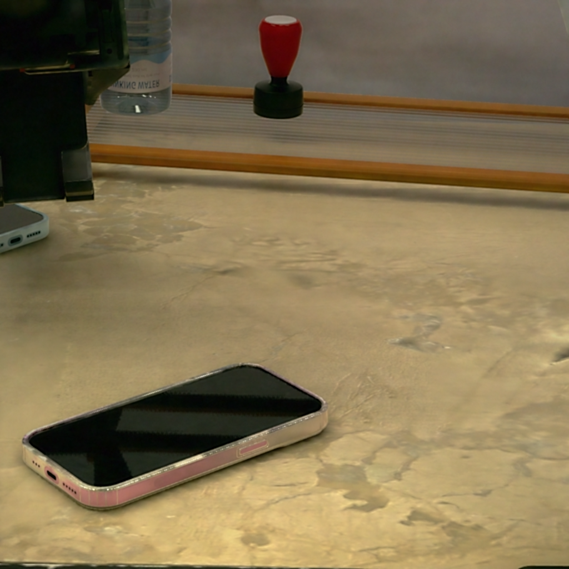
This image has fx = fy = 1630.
nearest to cam (the black phone at (x=72, y=453)|the small round stamp at (x=282, y=58)) ... the black phone
nearest to cam (the point at (x=541, y=8)|the point at (x=108, y=404)) ... the point at (x=108, y=404)
nearest to cam (the point at (x=388, y=294)|the point at (x=320, y=67)) ... the point at (x=388, y=294)
